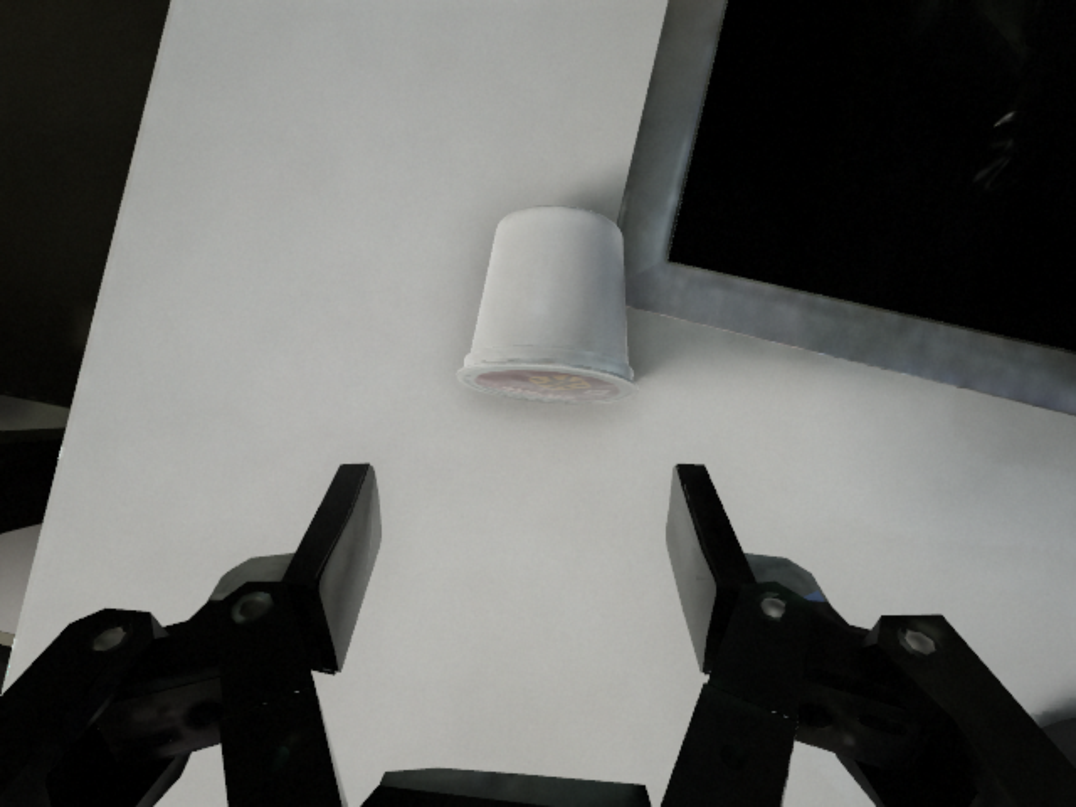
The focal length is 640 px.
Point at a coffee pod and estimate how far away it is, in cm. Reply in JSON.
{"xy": [557, 345], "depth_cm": 15.5}
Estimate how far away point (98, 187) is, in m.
1.06
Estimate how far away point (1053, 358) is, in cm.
20.2
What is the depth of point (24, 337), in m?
1.06
